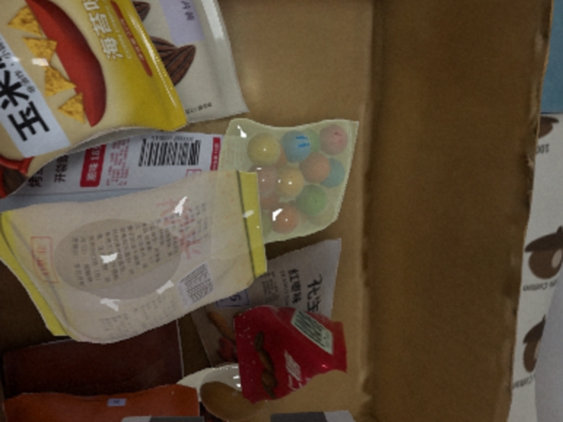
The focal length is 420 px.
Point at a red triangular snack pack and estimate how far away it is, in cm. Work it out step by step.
Position in the image: (289, 335)
Edge pixels: (237, 357), (345, 342)
Apparent size = √((345 − 237)² + (357 − 342)²) = 109 px
Real size ≈ 6.2 cm
Depth = focal length × real size / apparent size = 420 × 6.2 / 109 = 23.9 cm
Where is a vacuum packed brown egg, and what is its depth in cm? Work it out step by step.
Position in the image: (209, 381)
Edge pixels: (202, 369), (254, 415)
Apparent size = √((254 − 202)² + (415 − 369)²) = 69 px
Real size ≈ 4.3 cm
Depth = focal length × real size / apparent size = 420 × 4.3 / 69 = 26.2 cm
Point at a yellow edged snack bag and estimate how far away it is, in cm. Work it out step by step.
Position in the image: (165, 250)
Edge pixels: (22, 283), (262, 236)
Apparent size = √((262 − 22)² + (283 − 236)²) = 245 px
Real size ≈ 12.5 cm
Depth = focal length × real size / apparent size = 420 × 12.5 / 245 = 21.4 cm
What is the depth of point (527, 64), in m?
0.187
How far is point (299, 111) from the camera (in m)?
0.261
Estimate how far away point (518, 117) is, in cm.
19.4
